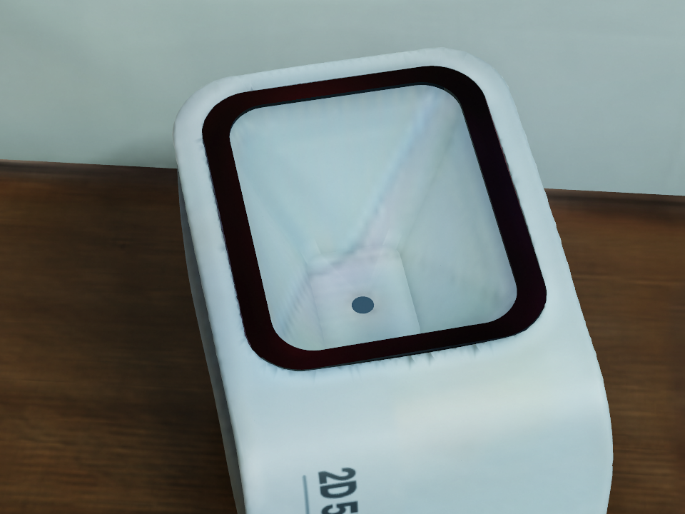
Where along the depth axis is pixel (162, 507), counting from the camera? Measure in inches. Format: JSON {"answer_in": 21.3}
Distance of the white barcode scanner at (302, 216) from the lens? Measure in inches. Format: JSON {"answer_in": 21.4}
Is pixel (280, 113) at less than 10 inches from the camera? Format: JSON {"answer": false}
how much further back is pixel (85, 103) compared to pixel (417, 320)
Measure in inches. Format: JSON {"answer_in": 4.2}
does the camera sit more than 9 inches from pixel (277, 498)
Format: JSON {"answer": true}
